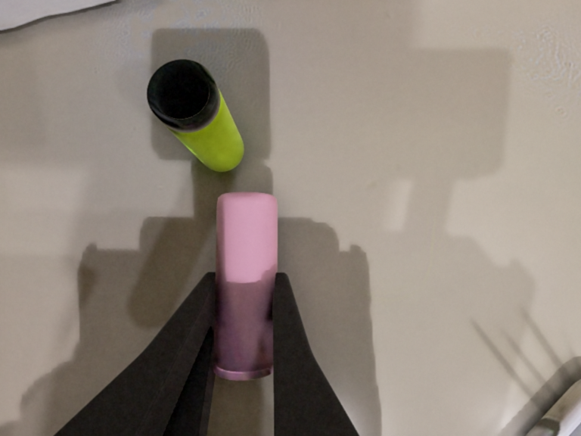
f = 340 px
### Give me the range from the camera to the lime green cylinder at (207, 118).
8.4 centimetres, roughly.

### how much left or right till im lined up with the lime green cylinder at (207, 118)
It comes to 0.8 centimetres to the left.

